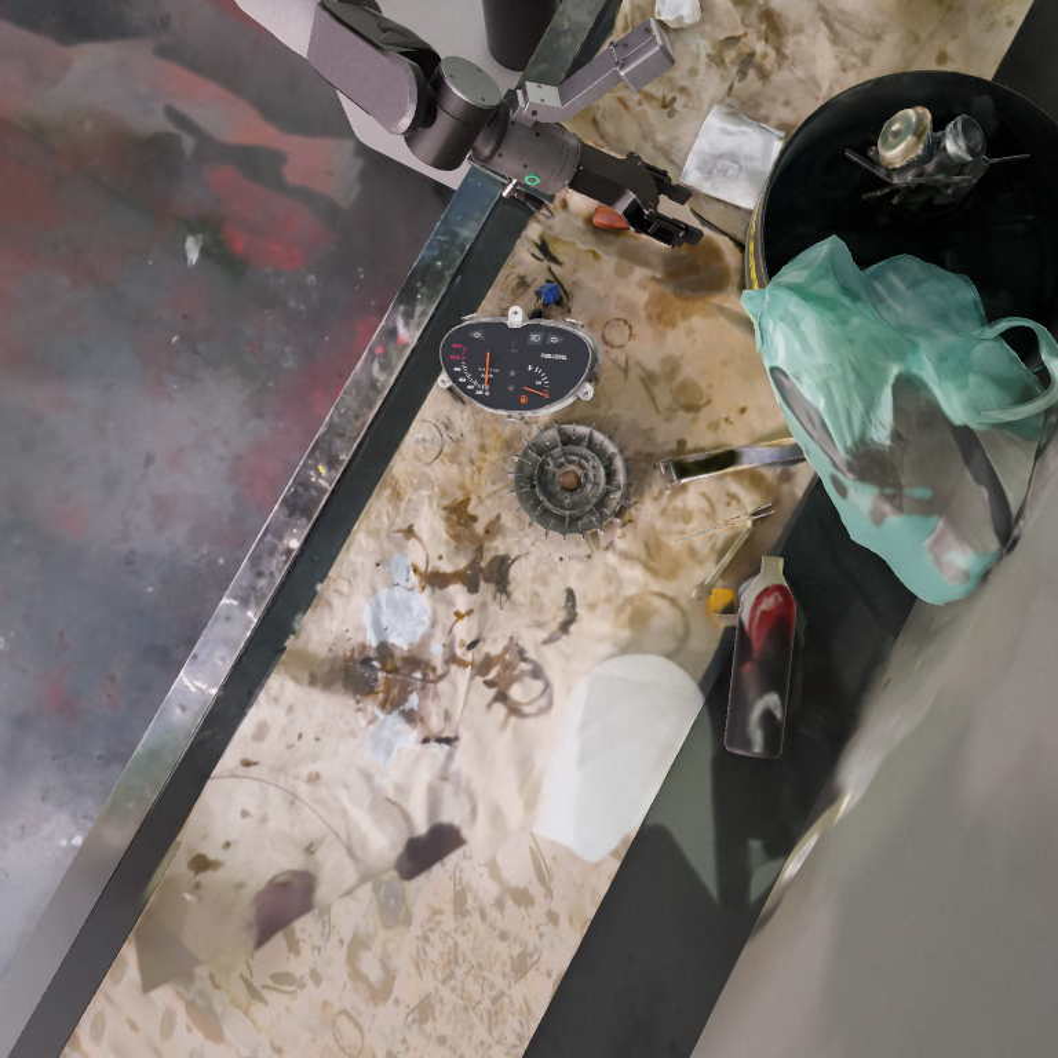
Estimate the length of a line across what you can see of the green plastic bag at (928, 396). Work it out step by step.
Actual span ≈ 35.6 cm
Edges: (835, 235), (1010, 538)
Span in the image = √((1010 - 835)² + (538 - 235)²) = 350 px
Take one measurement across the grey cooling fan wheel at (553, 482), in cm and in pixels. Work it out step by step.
Actual span ≈ 13.0 cm
Edges: (513, 485), (626, 477)
Span in the image = √((626 - 513)² + (485 - 477)²) = 113 px
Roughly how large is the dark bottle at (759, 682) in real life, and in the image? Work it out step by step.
Actual span ≈ 22.3 cm
Edges: (752, 756), (773, 556)
Span in the image = √((773 - 752)² + (756 - 556)²) = 201 px
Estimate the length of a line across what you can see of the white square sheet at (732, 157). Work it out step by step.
Actual span ≈ 10.4 cm
Edges: (715, 196), (751, 117)
Span in the image = √((751 - 715)² + (196 - 117)²) = 87 px
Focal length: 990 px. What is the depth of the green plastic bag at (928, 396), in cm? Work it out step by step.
Depth = focal length · actual span / span in the image = 990 · 35.6 / 350 = 100.7 cm
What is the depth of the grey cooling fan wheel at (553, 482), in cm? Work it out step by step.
Depth = focal length · actual span / span in the image = 990 · 13.0 / 113 = 113.9 cm
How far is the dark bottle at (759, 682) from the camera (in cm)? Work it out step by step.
Depth = focal length · actual span / span in the image = 990 · 22.3 / 201 = 109.8 cm
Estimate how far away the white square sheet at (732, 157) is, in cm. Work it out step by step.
Depth = focal length · actual span / span in the image = 990 · 10.4 / 87 = 118.3 cm
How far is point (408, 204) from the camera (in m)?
2.018
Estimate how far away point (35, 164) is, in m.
2.039
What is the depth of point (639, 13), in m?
1.198
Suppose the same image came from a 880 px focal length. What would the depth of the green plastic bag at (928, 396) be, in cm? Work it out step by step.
Depth = focal length · actual span / span in the image = 880 · 35.6 / 350 = 89.5 cm
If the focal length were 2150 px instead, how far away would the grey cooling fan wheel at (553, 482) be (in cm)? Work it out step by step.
Depth = focal length · actual span / span in the image = 2150 · 13.0 / 113 = 247.3 cm
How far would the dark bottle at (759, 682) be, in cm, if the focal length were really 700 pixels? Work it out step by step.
Depth = focal length · actual span / span in the image = 700 · 22.3 / 201 = 77.7 cm
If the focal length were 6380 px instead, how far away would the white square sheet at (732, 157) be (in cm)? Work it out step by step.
Depth = focal length · actual span / span in the image = 6380 · 10.4 / 87 = 762.7 cm
